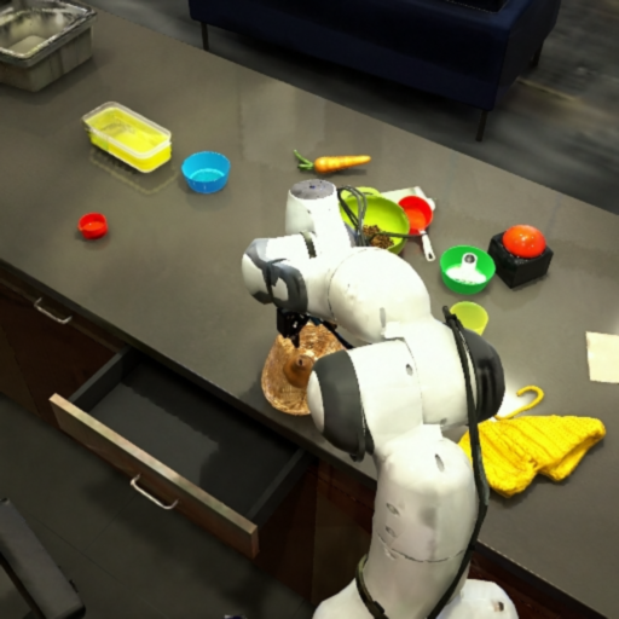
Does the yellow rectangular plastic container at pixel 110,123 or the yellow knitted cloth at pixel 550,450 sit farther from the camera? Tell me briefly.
The yellow rectangular plastic container.

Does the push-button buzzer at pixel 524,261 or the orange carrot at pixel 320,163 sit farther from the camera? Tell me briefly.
The orange carrot.

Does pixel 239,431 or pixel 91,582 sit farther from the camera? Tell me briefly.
Pixel 91,582.

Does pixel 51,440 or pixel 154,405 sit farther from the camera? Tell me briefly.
Pixel 51,440.

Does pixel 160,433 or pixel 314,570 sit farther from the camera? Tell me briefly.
Pixel 314,570.

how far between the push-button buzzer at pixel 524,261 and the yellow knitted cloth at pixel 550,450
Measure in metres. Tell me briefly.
It's about 0.45 m.

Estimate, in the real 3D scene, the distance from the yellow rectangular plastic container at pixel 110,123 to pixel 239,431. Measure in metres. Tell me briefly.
Just about 0.97 m.

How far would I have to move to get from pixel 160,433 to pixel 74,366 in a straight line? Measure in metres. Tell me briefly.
It's about 0.49 m.

